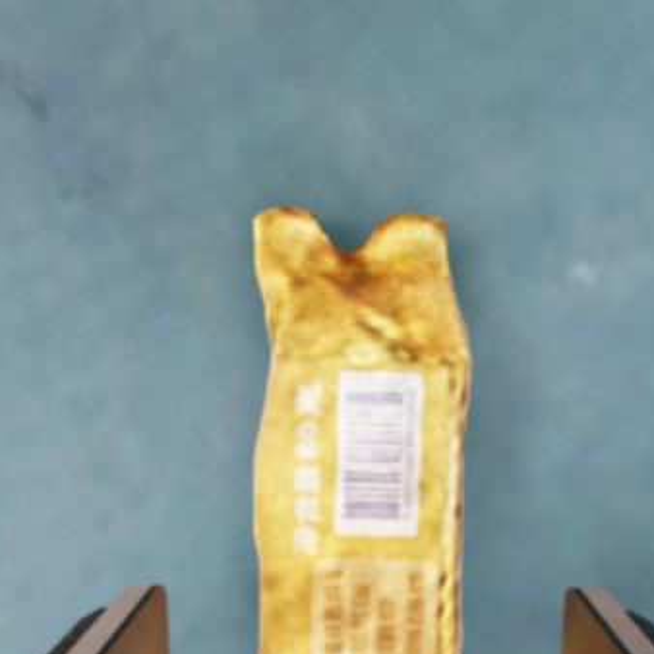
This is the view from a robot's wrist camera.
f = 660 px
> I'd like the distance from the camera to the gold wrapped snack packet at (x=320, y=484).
15 cm
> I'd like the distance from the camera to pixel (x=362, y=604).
15 cm
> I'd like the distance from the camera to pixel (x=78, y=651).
11 cm
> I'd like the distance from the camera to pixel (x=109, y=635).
11 cm
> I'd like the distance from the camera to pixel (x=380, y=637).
15 cm
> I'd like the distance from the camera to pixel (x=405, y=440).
15 cm
